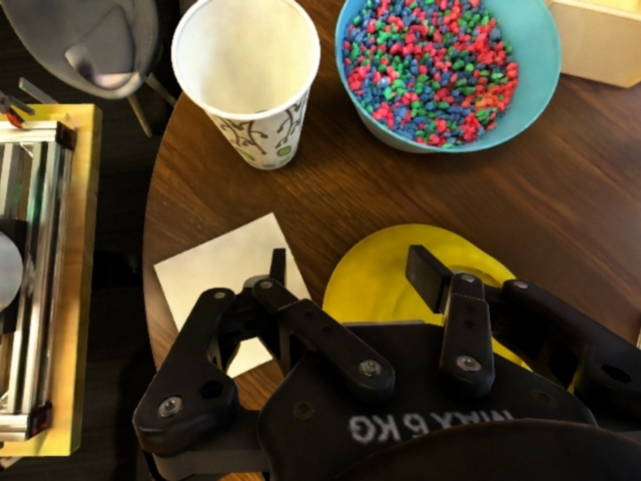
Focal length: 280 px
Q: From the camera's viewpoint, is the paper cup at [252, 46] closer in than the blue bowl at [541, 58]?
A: Yes.
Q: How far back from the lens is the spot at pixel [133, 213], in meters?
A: 1.279 m.
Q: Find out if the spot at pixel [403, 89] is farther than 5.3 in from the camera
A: Yes.
